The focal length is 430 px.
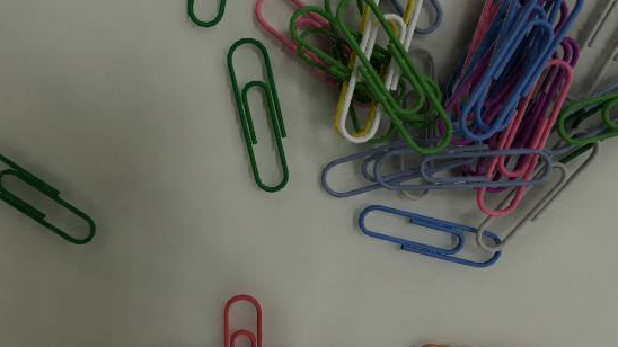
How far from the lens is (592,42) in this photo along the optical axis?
92mm

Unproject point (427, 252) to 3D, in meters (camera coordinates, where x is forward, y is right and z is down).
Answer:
(0.098, 0.024, 0.016)

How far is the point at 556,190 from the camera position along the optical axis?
0.317 ft

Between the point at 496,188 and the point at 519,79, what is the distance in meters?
0.022

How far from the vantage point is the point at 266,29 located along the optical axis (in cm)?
8.1

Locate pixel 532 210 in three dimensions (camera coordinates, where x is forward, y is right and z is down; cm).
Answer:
(9.7, 4.4, 0.7)

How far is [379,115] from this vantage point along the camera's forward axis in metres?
0.079

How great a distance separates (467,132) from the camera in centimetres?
8.0

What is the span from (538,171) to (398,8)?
4.3cm

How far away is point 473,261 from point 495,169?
0.021 metres

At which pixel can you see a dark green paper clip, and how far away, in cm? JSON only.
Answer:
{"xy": [21, 206], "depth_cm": 8.1}

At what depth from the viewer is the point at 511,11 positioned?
0.259ft

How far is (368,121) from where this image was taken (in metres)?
0.083

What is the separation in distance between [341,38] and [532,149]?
0.040 m

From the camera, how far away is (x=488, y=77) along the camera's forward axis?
0.078 m
